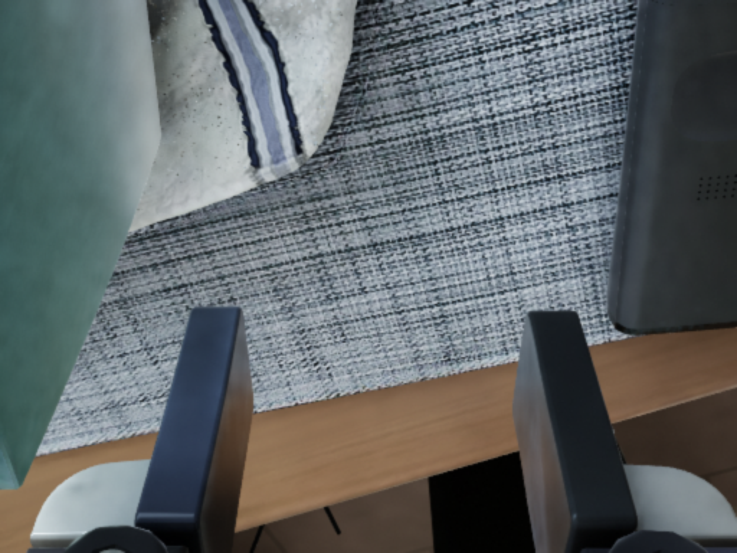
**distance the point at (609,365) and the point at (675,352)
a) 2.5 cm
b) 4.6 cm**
a)

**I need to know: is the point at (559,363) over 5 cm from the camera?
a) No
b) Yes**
b)

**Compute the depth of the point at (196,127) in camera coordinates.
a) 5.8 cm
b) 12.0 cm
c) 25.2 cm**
c)

